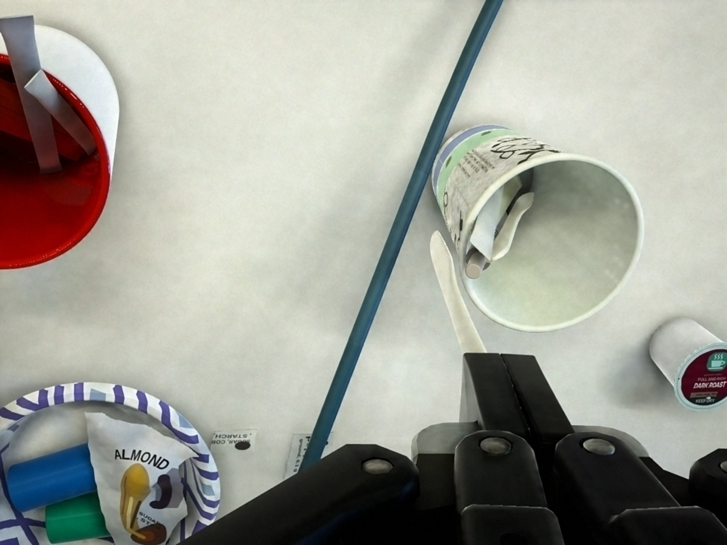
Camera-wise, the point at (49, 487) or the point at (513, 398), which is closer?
The point at (513, 398)
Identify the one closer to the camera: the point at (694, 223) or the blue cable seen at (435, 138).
The blue cable seen at (435, 138)
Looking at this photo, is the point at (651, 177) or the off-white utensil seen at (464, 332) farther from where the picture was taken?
The point at (651, 177)
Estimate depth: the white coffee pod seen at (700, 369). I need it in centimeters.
51.5 cm
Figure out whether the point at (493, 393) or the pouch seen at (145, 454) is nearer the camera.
The point at (493, 393)
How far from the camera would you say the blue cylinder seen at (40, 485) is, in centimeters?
48.7 cm
